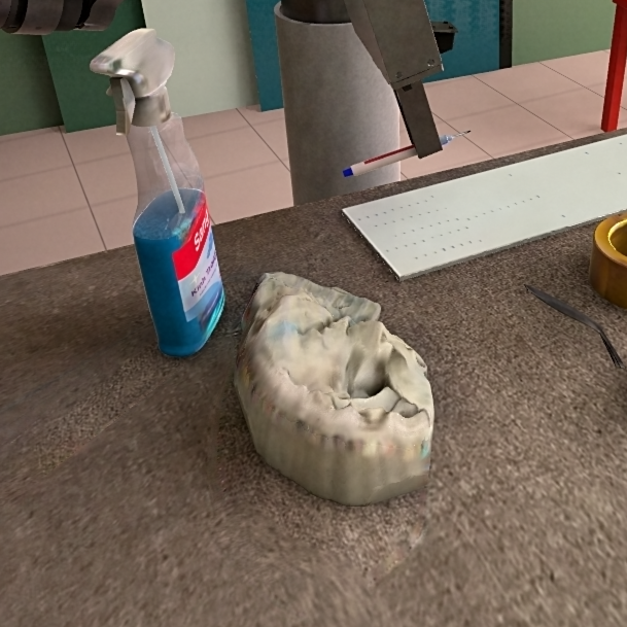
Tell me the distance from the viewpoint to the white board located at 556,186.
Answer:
35.1 inches
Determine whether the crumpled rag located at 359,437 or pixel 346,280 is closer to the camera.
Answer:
the crumpled rag located at 359,437
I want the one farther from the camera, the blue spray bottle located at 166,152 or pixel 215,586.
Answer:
the blue spray bottle located at 166,152
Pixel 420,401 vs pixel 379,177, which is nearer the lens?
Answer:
pixel 420,401
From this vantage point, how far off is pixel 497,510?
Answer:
22.3 inches
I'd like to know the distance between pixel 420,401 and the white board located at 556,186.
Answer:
15.6 inches
